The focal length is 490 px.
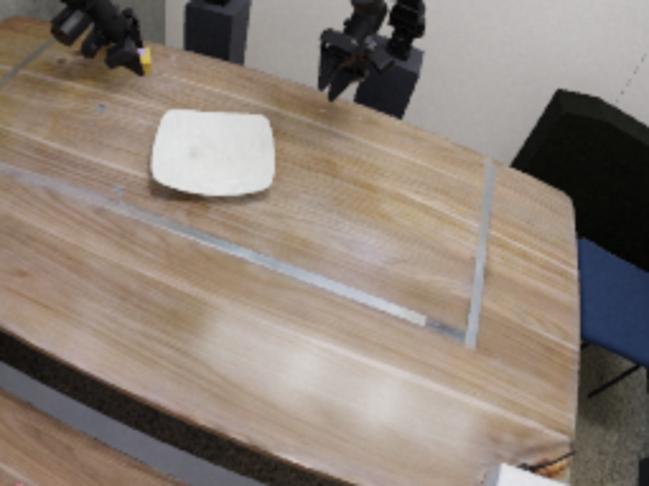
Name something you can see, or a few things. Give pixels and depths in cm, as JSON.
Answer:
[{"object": "white plate", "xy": [204, 161], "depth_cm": 82.5}]

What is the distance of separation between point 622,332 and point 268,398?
1.336 m

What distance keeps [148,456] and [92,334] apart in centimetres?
20.7

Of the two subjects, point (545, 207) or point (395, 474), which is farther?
point (545, 207)

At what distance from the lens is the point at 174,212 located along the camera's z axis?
752mm

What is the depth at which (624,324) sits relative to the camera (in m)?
1.435

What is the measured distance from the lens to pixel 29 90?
0.861 m

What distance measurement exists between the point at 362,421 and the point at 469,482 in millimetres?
178

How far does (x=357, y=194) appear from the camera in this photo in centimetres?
86.5

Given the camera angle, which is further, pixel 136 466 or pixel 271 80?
pixel 271 80

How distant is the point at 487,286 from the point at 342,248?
10.28 inches

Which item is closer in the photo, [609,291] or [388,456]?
[388,456]

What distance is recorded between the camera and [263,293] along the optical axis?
2.300 ft

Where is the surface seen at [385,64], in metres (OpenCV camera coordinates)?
(0.114, -0.310, 0.821)

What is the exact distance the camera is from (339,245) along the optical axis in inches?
30.98

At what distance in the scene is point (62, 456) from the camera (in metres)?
0.601

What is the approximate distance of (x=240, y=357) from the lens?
63.4 cm

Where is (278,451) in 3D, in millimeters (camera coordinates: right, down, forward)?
(-51, 259, 571)
